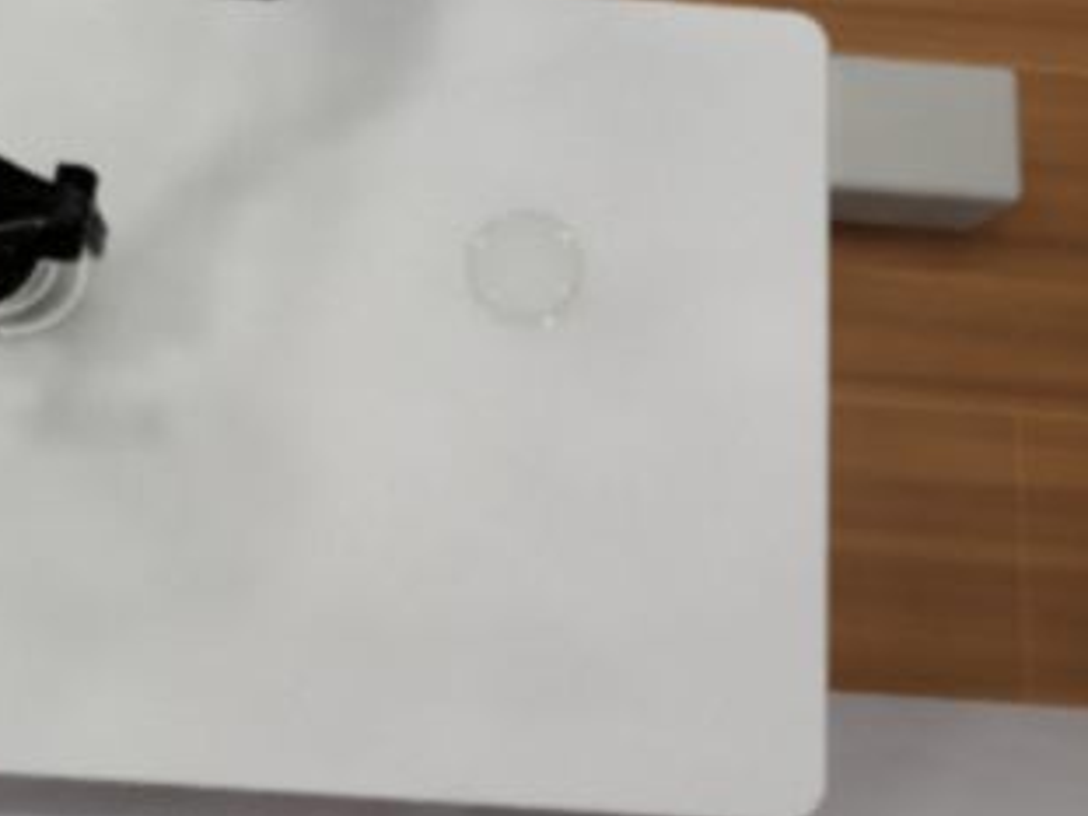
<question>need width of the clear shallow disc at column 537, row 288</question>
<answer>8.9 cm</answer>
